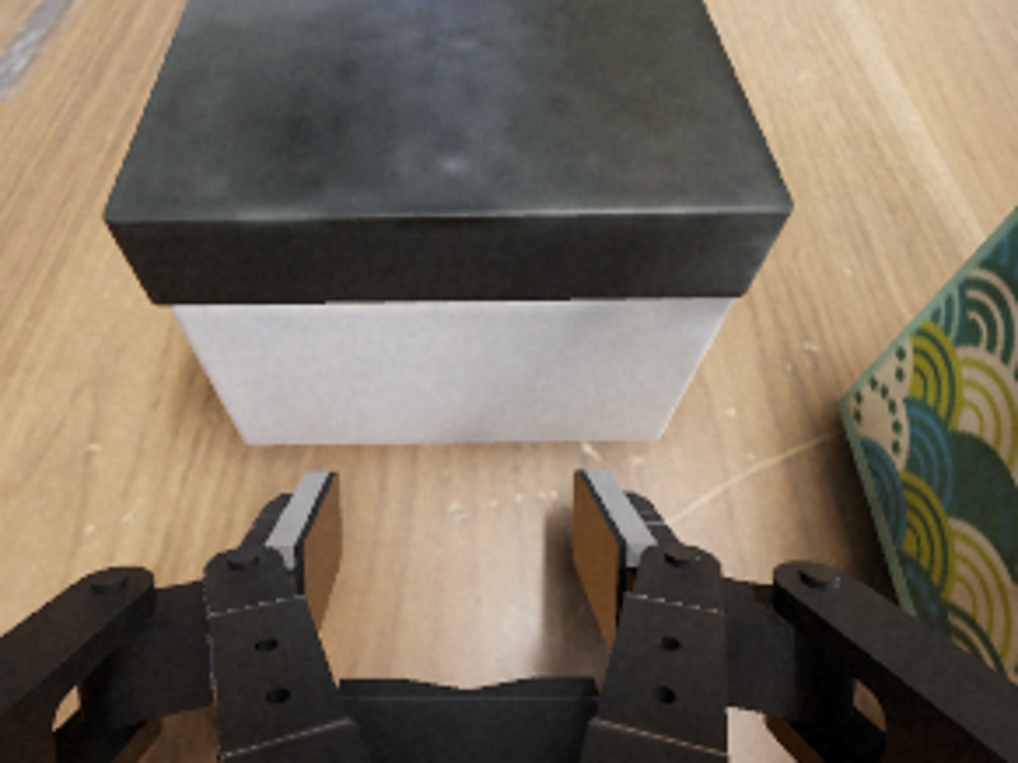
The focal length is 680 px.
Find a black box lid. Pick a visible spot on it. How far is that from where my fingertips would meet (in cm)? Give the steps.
Where the fingertips would meet: pixel (457, 521), depth ≈ 14.9 cm
Black box lid: pixel (344, 131), depth ≈ 12.3 cm
Forward = object depth - fingertip depth = 12.3 - 14.9 = -2.6 cm
Right of the fingertips ≈ -2.1 cm
Down from the fingertips ≈ -7.7 cm
Total distance = √(forward² + right² + down²) = √((-2.6)² + (-2.1)² + (-7.7)²) = 8.4 cm
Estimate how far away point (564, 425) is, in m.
0.170
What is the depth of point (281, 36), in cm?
14.1
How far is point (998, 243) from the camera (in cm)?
12.9
